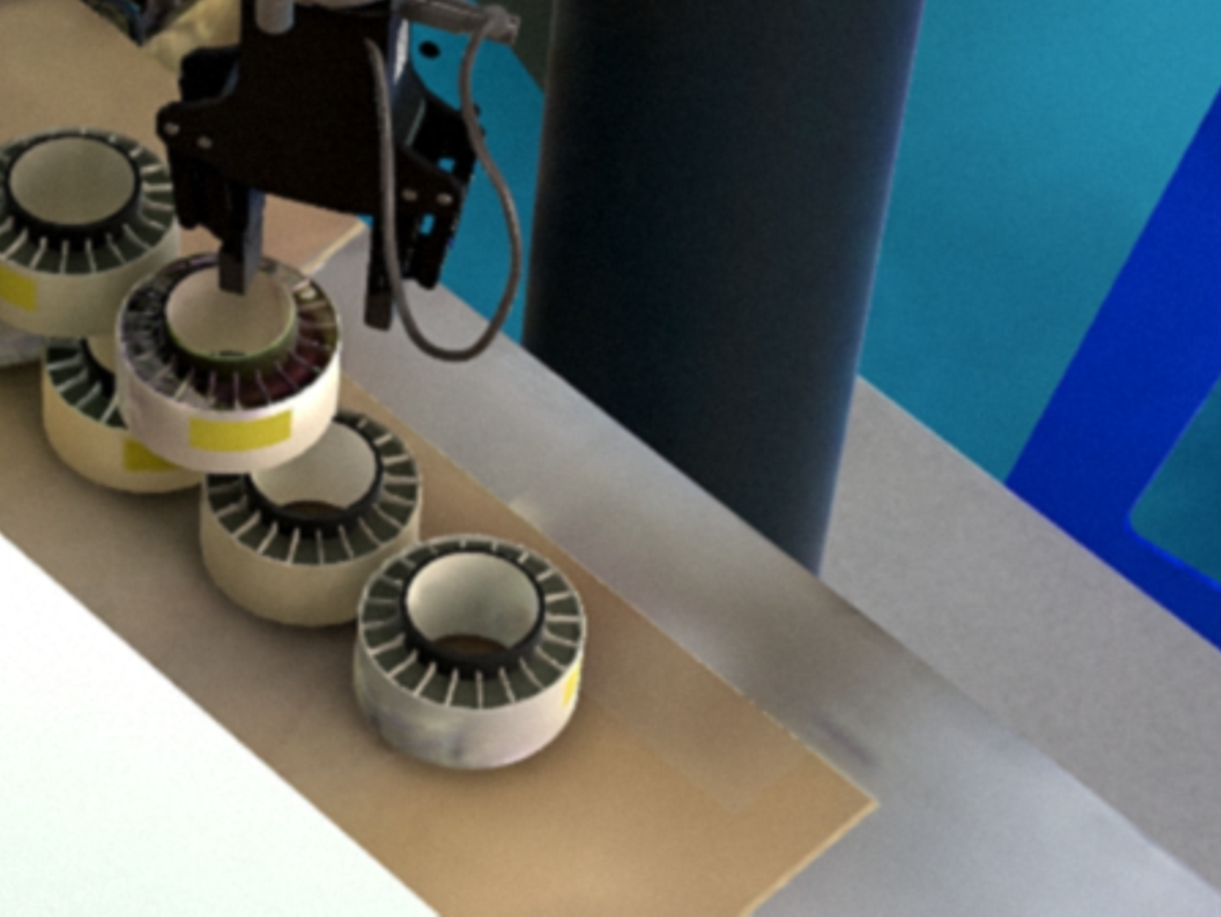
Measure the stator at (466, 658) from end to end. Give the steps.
Physical span ≈ 7.2 cm
Edge pixels: (454, 766), (481, 536)
Apparent span = √((481 - 454)² + (766 - 536)²) = 232 px
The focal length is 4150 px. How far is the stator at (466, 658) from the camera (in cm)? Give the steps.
Distance = focal length × physical span / apparent span = 4150 × 7.2 / 232 = 128.8 cm
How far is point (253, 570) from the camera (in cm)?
123.8
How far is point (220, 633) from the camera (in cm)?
125.0
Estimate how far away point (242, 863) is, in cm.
61.2
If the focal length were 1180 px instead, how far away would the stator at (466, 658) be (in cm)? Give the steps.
Distance = focal length × physical span / apparent span = 1180 × 7.2 / 232 = 36.6 cm
